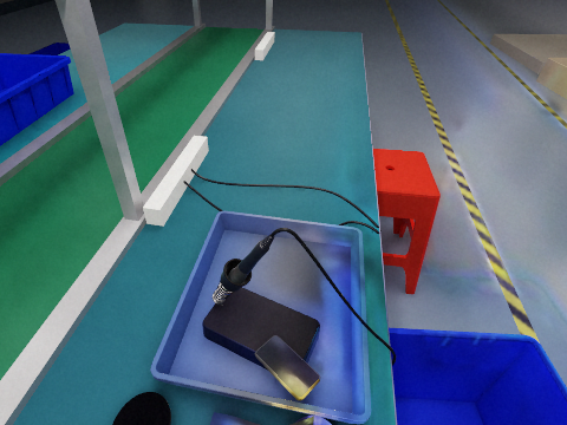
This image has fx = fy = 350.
**Work out which of the small rounded rectangular slab seen at 274,354 and the blue crate seen at 19,90 is closer to the camera.**
small rounded rectangular slab

**Which one's further back, the surface at 561,309 or the soldering iron stand seen at 233,313?**
surface at 561,309

**which of the red stool seen at 411,171 and the surface at 464,262 does the camera see from farther away**
surface at 464,262

**Camera-to-surface at 509,342 range in centimetres? Number only.**
94.2

